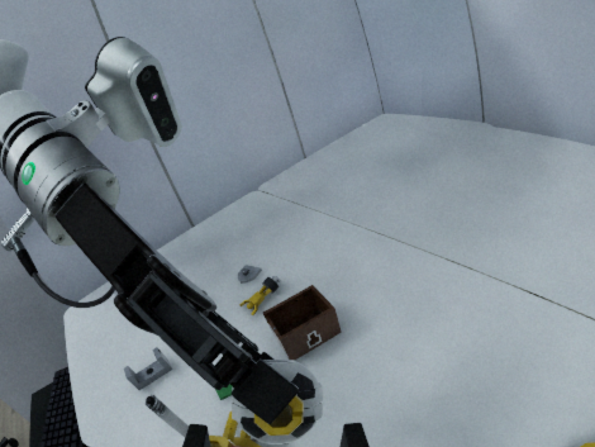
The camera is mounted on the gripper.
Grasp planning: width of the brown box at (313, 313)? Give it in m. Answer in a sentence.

I'd put it at 0.081 metres.

